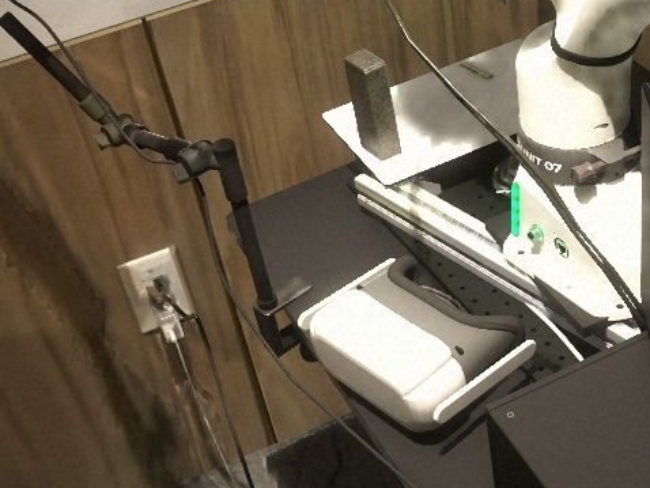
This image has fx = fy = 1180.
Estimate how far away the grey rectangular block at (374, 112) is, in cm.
139.9
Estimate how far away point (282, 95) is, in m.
1.755
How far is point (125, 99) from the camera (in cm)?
165.7
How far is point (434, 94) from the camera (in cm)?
152.3
